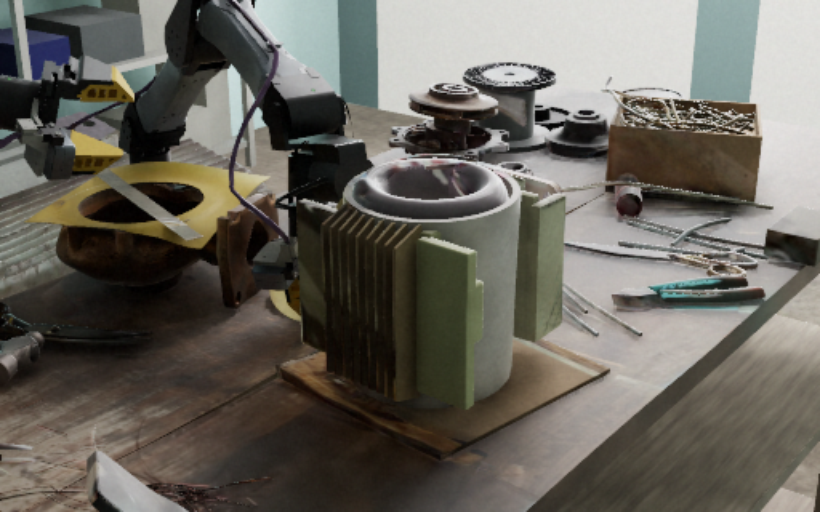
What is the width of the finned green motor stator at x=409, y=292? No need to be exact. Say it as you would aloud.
twenty-eight centimetres
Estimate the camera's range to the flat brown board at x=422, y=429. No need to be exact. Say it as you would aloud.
one hundred seventeen centimetres
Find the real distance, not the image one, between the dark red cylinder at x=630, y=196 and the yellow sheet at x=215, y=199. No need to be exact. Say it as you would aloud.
sixty-two centimetres
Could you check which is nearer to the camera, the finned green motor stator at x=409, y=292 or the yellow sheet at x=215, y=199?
the finned green motor stator
